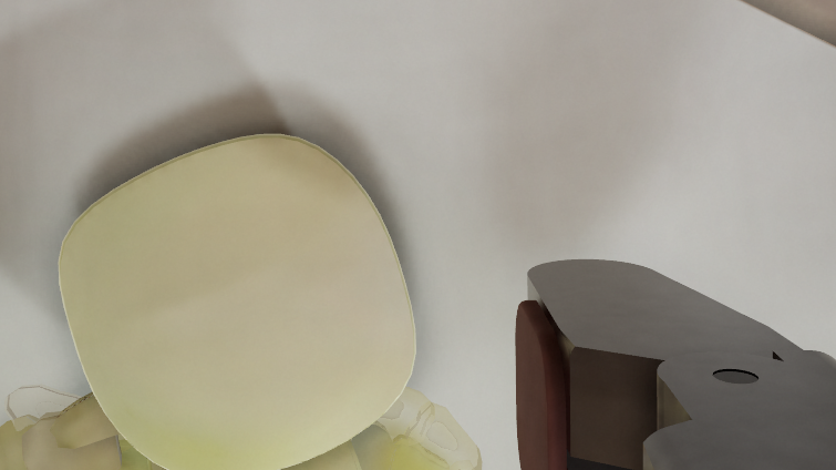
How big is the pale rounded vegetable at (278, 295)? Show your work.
Actual size ≈ 6.5 cm
Edges: (80, 362), (397, 256)
Apparent size = √((397 − 80)² + (362 − 256)²) = 334 px
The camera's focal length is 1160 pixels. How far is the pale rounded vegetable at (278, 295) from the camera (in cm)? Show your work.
Depth = focal length × actual size ÷ apparent size = 1160 × 6.5 ÷ 334 = 22.6 cm
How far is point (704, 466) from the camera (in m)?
0.111
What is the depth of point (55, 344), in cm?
24.7
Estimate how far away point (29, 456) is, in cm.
24.0
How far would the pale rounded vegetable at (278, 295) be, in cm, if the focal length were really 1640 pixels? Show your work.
Depth = focal length × actual size ÷ apparent size = 1640 × 6.5 ÷ 334 = 31.9 cm
